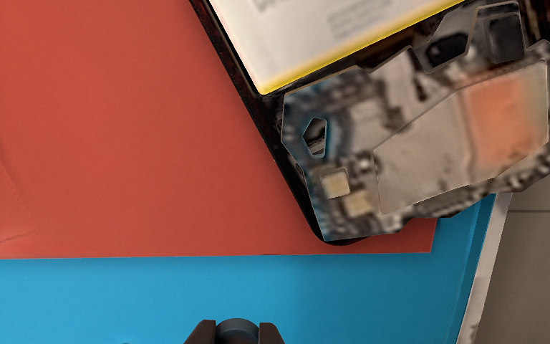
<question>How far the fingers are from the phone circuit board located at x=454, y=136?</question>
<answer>Around 0.069 m</answer>
